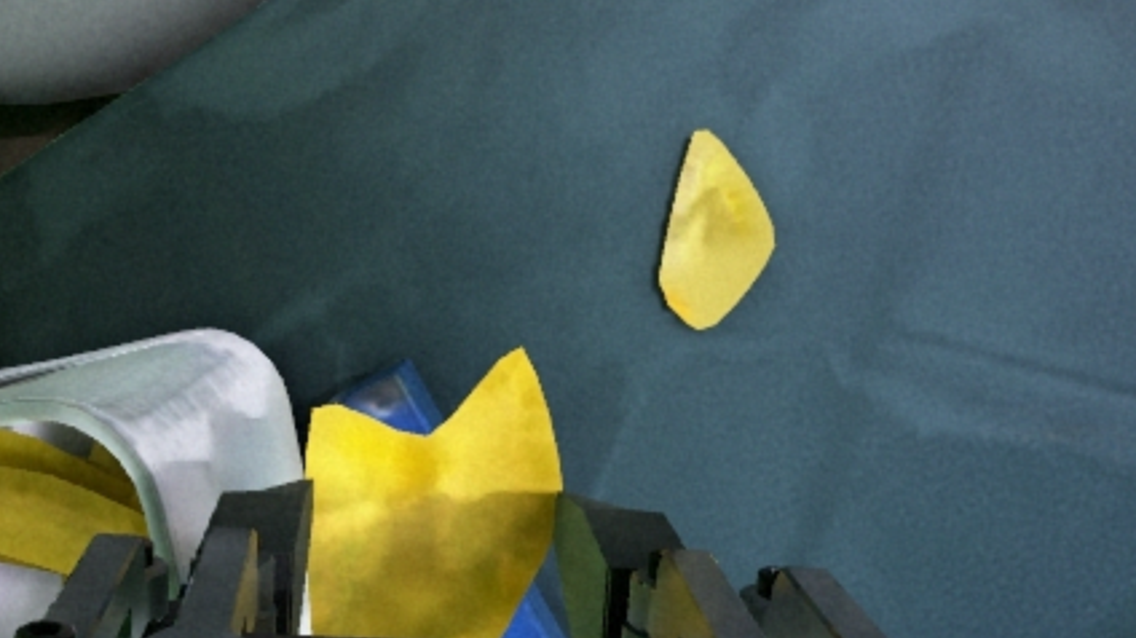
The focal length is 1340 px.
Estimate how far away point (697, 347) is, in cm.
37.0
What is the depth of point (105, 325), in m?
0.391
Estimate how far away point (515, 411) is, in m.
0.228
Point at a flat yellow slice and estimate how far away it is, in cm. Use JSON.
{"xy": [724, 202], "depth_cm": 36.0}
